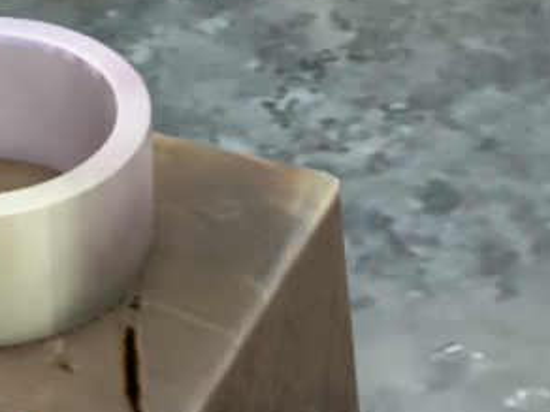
deeper of the point at (42, 392) and the point at (447, 330) ... the point at (447, 330)
deeper of the point at (392, 345) and the point at (57, 230) ... the point at (392, 345)
deeper of the point at (193, 185) and the point at (362, 6) ... the point at (362, 6)
the point at (494, 145) depth value ... 1.01m
